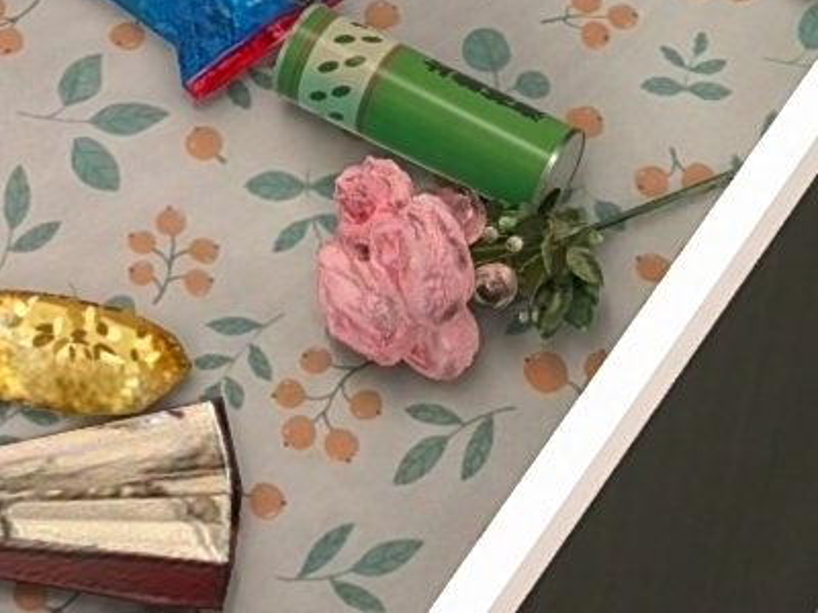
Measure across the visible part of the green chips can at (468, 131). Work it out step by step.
Real size ≈ 20.2 cm
Endpoints: (284, 42), (571, 181)
Apparent size = √((571 − 284)² + (181 − 42)²) = 319 px
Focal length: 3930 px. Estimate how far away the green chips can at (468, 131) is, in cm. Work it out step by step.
Depth = focal length × real size / apparent size = 3930 × 20.2 / 319 = 248.9 cm
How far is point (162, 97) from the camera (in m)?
2.554
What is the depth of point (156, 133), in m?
2.536
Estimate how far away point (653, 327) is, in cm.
124.4
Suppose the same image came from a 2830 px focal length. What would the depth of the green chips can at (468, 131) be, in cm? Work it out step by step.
Depth = focal length × real size / apparent size = 2830 × 20.2 / 319 = 179.2 cm
